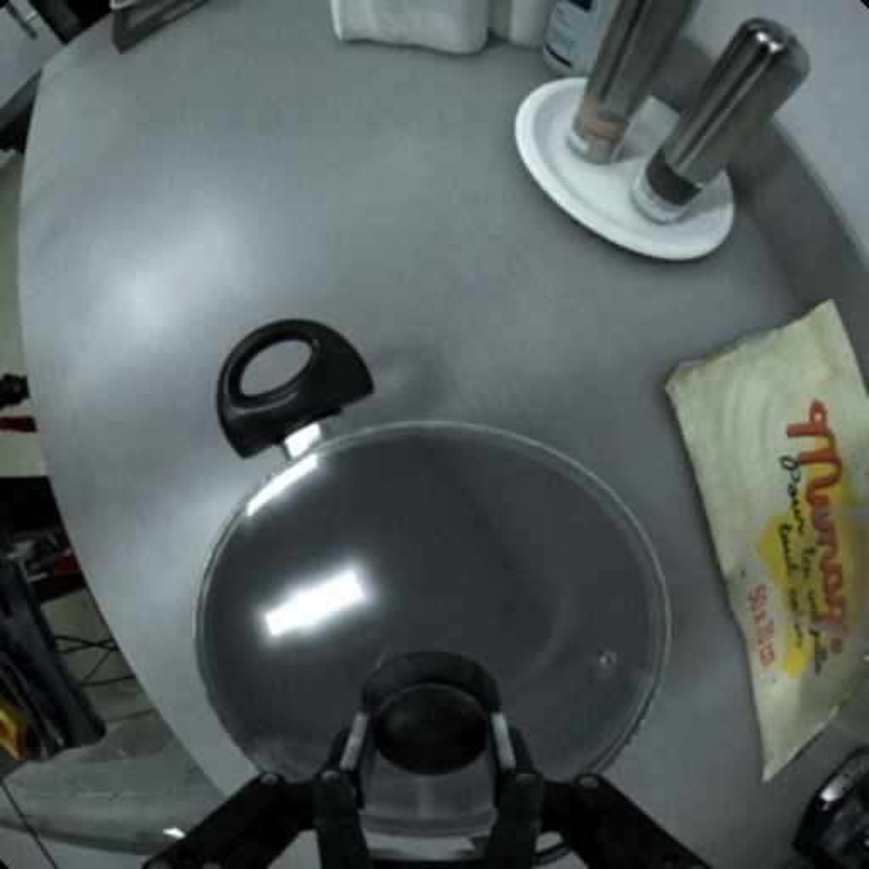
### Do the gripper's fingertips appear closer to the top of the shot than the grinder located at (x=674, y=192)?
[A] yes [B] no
[B] no

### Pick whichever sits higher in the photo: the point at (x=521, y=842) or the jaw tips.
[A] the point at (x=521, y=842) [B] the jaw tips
[B] the jaw tips

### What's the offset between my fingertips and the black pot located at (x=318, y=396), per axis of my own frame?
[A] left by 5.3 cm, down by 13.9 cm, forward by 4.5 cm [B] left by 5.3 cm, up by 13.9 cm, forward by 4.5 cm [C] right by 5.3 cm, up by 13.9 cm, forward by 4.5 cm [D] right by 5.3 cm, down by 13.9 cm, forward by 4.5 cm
[B] left by 5.3 cm, up by 13.9 cm, forward by 4.5 cm

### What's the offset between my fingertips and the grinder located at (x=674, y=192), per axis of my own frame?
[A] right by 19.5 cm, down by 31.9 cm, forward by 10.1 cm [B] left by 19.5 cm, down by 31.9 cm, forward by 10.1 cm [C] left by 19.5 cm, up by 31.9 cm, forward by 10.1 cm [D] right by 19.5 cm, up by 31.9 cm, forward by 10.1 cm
[D] right by 19.5 cm, up by 31.9 cm, forward by 10.1 cm

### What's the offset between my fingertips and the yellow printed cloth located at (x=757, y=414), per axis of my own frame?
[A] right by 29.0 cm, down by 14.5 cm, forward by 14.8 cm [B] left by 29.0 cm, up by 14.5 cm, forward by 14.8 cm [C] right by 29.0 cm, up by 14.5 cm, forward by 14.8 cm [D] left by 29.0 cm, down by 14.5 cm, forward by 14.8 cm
[C] right by 29.0 cm, up by 14.5 cm, forward by 14.8 cm

